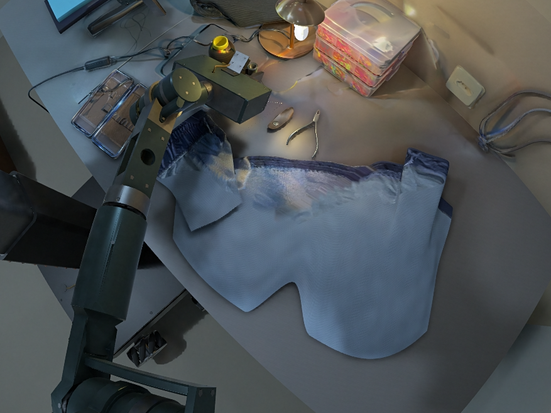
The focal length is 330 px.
- Which of the two, the dark narrow strip at (98, 25) or the surface at (227, 338), is further from the camera?
1: the surface at (227, 338)
2: the dark narrow strip at (98, 25)
- 1
- Estimate how far from the lens the copper desk lamp at (311, 13) is.
1: 39 centimetres
2: 8 centimetres
3: 23 centimetres
4: 14 centimetres
- 1
- Depth-wise, which is further back, the cables at (546, 95) or the plastic storage box at (366, 34)?
1: the plastic storage box
2: the cables
- 1
- From the camera, how far is the blue denim shorts at (262, 208)?
1: 89 centimetres
2: 58 centimetres
- 2
